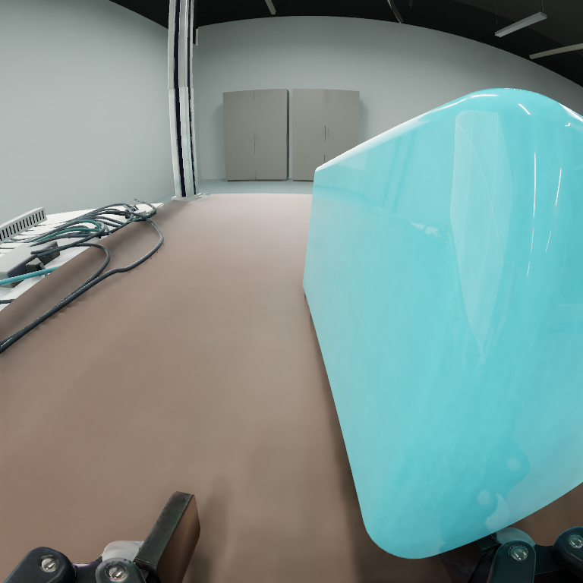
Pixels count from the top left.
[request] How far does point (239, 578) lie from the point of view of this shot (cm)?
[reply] 7.3
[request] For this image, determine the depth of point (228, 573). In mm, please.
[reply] 75
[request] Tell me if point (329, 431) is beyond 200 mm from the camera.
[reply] No.
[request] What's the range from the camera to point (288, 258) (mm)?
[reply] 323
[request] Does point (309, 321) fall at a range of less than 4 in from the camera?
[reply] No.
